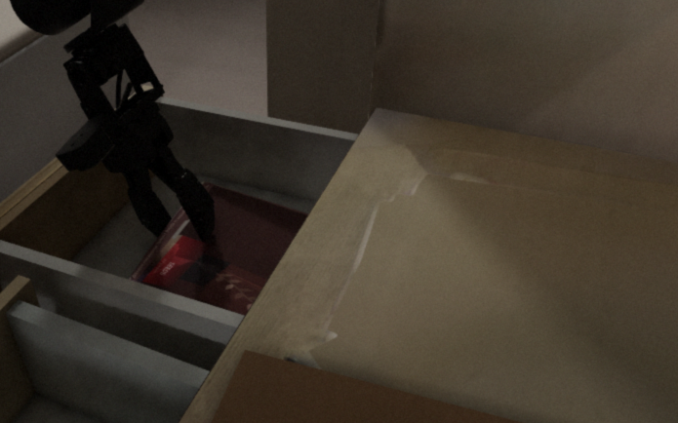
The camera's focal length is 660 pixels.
Find the distance between the spot at (x=591, y=69) and the camera. Don't use digits. Answer: eight hundred two millimetres
Is the spot at (x=47, y=308) more in the foreground than the spot at (x=495, y=368)? Answer yes or no. Answer: no
I'd like the distance from the camera to the spot at (x=598, y=351). Don't use digits. Answer: five hundred ninety-nine millimetres
Find the distance between the spot at (x=173, y=326) and the camera. Don't use digits. Answer: six hundred sixty-three millimetres
Give the 3D distance separating the spot at (x=173, y=326) and the spot at (x=358, y=299). Don't use digits. Answer: one hundred ninety-four millimetres
Say the depth of the spot at (x=558, y=331). Don't use digits. Answer: six hundred fourteen millimetres
Find the depth of the spot at (x=358, y=299). Don't use digits. Answer: six hundred twenty-eight millimetres
